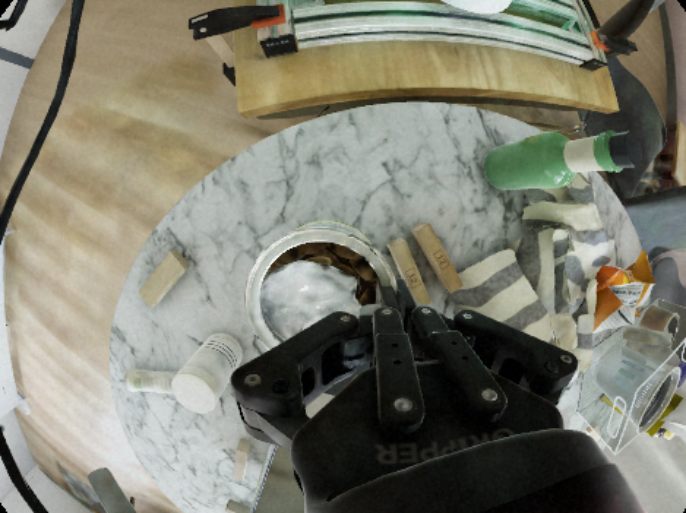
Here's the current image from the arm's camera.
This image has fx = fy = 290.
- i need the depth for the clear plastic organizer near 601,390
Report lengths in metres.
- Around 0.281m.
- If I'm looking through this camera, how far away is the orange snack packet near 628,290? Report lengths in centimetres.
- The orange snack packet near 628,290 sits about 25.5cm away.
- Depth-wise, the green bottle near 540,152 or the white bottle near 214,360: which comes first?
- The green bottle sits closer.
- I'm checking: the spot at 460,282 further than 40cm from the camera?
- No
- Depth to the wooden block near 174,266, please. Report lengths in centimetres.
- Maybe 27.5cm.
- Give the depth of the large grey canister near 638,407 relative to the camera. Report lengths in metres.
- Roughly 0.210m.
